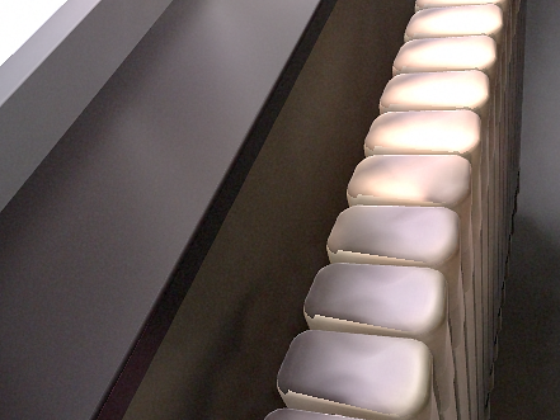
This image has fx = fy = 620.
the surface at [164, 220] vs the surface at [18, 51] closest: The surface at [164, 220].
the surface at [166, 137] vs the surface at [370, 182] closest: The surface at [166, 137].
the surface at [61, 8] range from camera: 480 millimeters.
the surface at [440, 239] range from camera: 438 millimeters.
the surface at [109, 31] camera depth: 487 millimeters.
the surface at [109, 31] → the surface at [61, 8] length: 38 millimeters.
